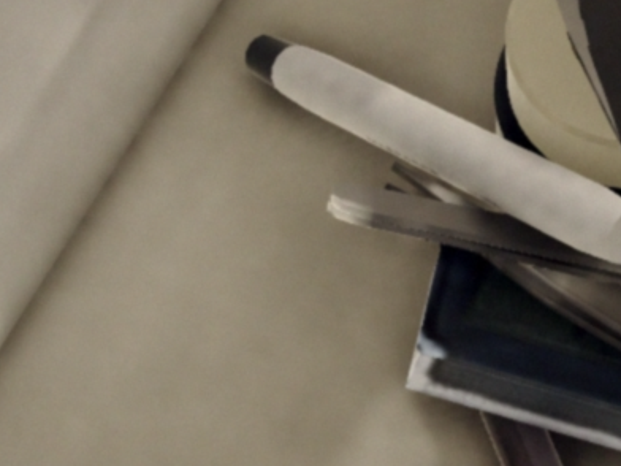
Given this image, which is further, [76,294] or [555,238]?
[76,294]

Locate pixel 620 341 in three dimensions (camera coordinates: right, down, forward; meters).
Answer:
(0.055, 0.019, 0.354)

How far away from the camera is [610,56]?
0.276 meters

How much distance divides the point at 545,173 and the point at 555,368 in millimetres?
35

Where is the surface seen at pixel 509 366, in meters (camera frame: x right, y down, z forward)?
(0.035, 0.023, 0.348)

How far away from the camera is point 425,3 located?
1.380 ft

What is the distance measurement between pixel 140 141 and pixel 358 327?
6.3 centimetres

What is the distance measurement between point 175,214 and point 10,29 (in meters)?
0.065

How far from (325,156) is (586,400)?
0.282 ft

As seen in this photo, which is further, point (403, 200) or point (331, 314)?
point (331, 314)

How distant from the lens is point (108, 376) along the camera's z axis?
389mm

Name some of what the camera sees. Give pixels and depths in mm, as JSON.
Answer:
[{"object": "dark blue digital meter", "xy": [525, 343], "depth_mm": 352}, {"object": "white marker", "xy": [509, 165], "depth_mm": 348}]

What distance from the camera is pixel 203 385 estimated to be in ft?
1.267

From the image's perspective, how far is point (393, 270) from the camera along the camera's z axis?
393mm

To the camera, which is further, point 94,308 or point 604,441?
point 94,308

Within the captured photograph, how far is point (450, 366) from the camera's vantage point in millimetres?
353

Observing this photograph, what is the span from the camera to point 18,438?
0.386m

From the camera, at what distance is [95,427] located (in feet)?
1.263
